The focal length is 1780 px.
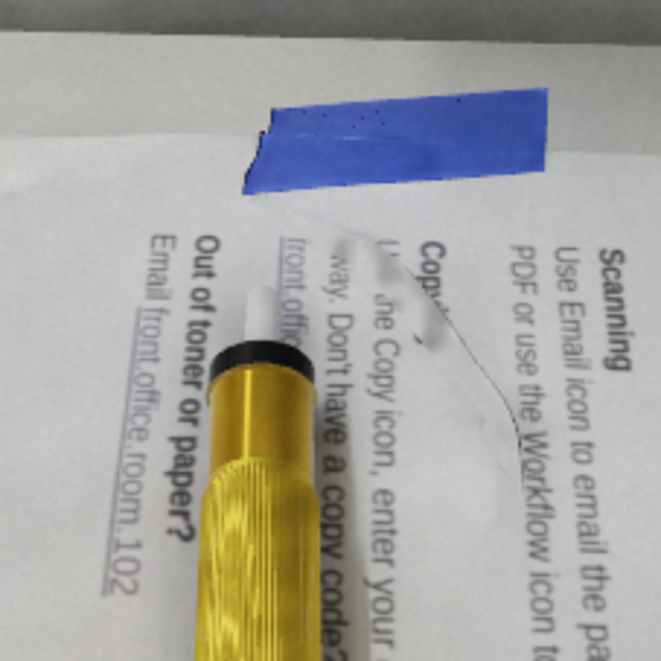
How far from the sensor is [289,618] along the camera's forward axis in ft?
0.91

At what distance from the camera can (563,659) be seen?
0.30 meters

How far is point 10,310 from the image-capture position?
33.8 cm

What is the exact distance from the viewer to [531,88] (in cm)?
37.9

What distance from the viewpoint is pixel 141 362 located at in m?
0.33

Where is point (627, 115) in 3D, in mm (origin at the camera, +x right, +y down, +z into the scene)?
(63, -46, 375)

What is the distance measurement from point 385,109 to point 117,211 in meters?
0.06

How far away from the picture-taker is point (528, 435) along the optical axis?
1.057 feet

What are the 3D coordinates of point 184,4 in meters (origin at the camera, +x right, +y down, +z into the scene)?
(-0.034, -0.075, 0.405)

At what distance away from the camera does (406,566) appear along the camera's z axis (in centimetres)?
30.6

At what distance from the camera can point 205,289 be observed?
34.3cm

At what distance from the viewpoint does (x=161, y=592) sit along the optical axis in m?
0.30

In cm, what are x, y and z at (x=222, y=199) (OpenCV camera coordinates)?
(-2.2, -2.6, 35.7)

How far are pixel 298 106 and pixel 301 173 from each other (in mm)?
21
